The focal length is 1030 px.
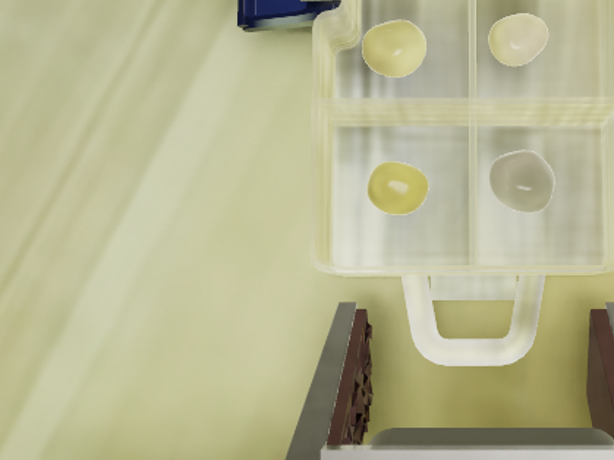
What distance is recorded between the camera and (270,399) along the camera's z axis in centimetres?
23.0

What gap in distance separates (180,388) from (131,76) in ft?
0.232

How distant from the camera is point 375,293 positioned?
8.98 inches

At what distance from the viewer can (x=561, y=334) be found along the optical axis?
22.1 cm

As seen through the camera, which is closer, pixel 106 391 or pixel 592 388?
pixel 592 388

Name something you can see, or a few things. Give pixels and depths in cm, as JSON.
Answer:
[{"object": "small grayish gemstone", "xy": [525, 176], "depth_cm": 21.3}]

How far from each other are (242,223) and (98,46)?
53 mm

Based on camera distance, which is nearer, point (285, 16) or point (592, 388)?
point (592, 388)

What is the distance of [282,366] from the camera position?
0.230m

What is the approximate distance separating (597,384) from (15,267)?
0.131 metres

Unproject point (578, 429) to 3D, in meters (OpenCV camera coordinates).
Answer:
(0.025, 0.018, 0.093)

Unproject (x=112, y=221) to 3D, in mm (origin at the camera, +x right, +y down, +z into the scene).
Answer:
(-42, -2, 238)

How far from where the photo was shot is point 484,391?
0.223m

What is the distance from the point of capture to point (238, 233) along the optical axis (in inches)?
9.19

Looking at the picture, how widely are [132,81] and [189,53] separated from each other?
14 millimetres

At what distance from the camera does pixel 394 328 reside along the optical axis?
227mm

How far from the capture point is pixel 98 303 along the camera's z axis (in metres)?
0.237
